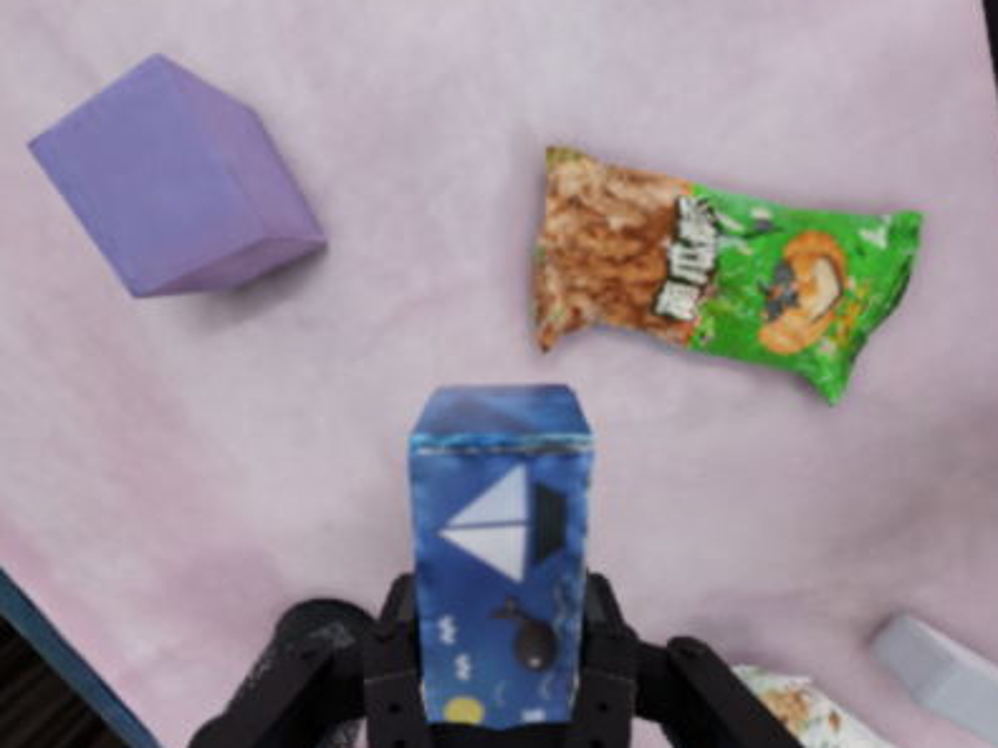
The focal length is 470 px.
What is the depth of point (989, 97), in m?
0.240
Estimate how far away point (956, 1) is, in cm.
22.9
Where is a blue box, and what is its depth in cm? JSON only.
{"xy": [529, 446], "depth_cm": 12.1}
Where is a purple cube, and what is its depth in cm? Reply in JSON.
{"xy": [188, 170], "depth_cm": 19.3}
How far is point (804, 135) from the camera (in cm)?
24.7
